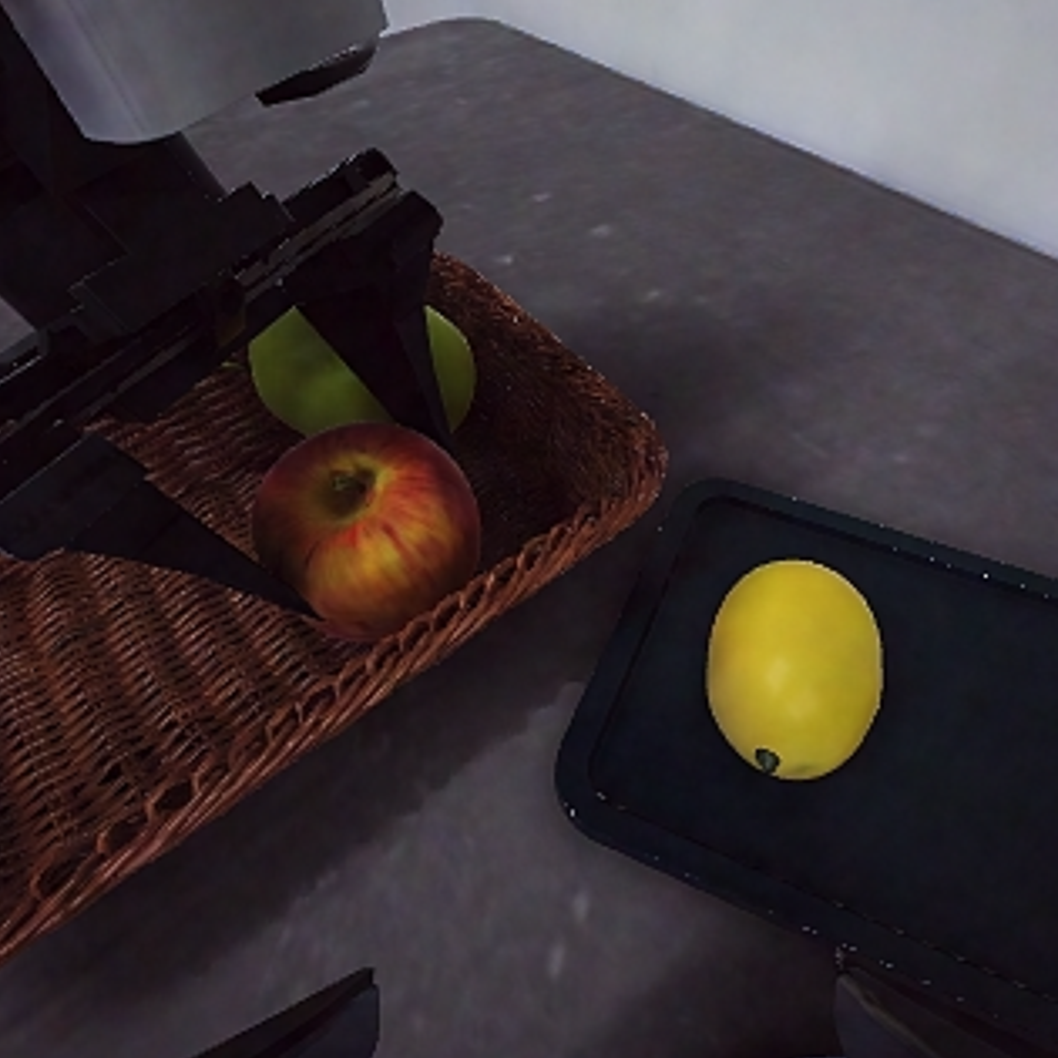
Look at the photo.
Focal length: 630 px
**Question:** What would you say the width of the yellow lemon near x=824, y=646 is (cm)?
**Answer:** Around 5.3 centimeters across.

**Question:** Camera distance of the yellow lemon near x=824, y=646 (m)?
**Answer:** About 0.185 meters.

